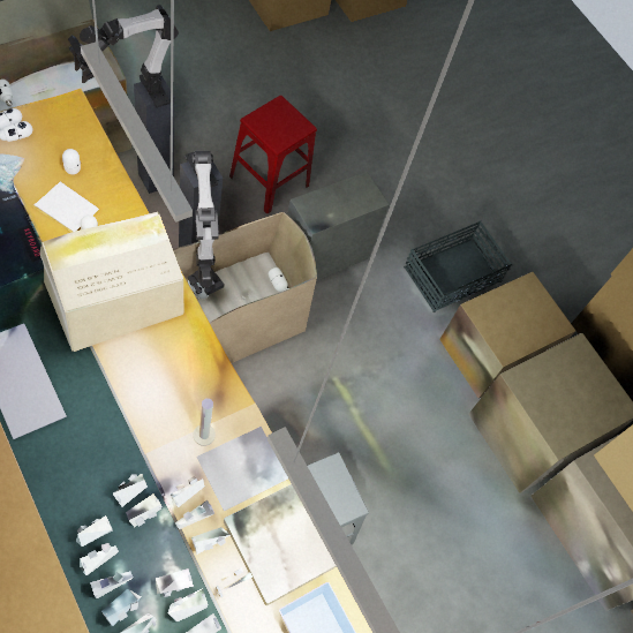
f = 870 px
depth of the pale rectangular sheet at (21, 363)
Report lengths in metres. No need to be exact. 3.3 metres
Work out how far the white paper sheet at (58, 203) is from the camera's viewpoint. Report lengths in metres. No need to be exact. 3.7 metres
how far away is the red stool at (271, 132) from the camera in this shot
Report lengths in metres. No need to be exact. 4.3 metres
